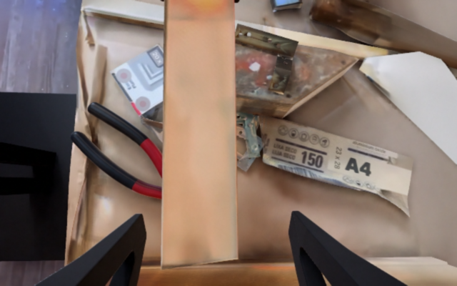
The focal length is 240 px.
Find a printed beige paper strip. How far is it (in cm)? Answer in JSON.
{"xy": [335, 166], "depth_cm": 25.9}
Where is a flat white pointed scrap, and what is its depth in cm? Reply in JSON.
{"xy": [428, 90], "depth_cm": 27.6}
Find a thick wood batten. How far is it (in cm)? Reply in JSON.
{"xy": [188, 114], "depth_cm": 14.2}
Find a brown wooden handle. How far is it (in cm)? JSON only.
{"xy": [403, 39], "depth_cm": 27.2}
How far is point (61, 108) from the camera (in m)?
0.91
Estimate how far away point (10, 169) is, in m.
0.86
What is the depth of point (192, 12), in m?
0.15
